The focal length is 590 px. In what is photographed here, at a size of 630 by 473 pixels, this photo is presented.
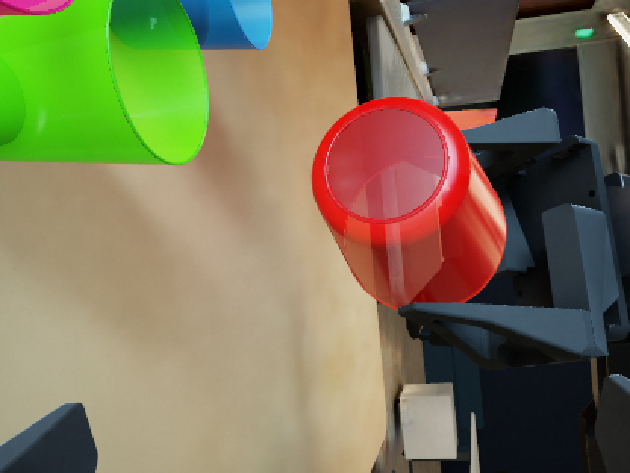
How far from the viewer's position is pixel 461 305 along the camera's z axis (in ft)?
0.806

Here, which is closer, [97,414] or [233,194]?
[97,414]

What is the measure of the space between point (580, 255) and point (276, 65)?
0.476m

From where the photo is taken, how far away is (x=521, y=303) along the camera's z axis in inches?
12.49

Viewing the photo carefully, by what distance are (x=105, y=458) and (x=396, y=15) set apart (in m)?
1.429

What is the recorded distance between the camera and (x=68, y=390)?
302 millimetres

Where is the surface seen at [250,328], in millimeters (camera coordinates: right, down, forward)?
(-55, 80, 528)

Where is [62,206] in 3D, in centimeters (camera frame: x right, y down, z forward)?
(-12.6, -1.5, 30.6)

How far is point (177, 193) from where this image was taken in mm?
420

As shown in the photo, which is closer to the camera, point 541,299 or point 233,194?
point 541,299

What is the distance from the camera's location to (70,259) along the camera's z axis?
30.9cm

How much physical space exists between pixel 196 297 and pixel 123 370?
0.097m

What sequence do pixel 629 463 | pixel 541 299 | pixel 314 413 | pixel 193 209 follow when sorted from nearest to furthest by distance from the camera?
pixel 629 463 < pixel 541 299 < pixel 193 209 < pixel 314 413

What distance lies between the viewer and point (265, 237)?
1.910 ft

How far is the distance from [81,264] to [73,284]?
0.46 inches

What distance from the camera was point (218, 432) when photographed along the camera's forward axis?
0.454 m

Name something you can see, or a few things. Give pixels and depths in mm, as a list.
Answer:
- red plastic cup (411,208): 191 mm
- green plastic cup (68,99): 216 mm

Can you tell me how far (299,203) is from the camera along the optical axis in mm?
699
